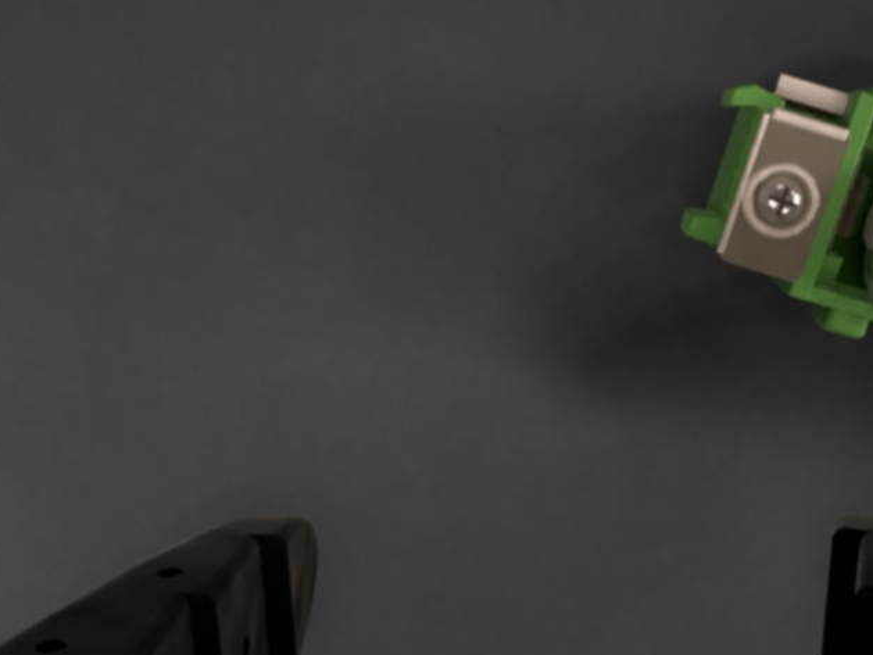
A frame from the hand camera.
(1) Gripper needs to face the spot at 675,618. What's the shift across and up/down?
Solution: 1.7 cm right; 2.4 cm down
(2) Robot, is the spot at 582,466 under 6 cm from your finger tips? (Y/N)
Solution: Y
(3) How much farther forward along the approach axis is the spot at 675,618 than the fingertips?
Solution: 2.6 cm
